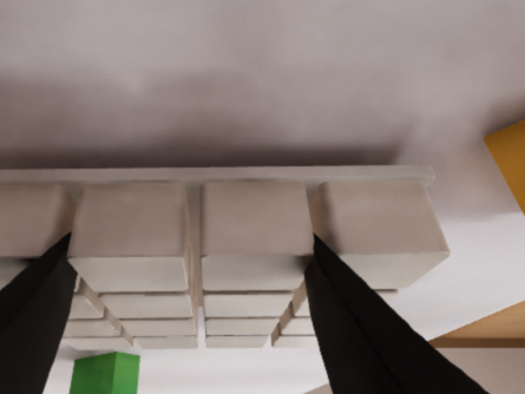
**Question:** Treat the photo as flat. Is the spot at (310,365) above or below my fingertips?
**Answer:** below

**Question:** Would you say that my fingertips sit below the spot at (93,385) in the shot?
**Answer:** no

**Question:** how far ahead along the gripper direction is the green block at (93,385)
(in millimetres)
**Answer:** 110

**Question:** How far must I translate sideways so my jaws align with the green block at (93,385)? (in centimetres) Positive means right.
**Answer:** -9.8

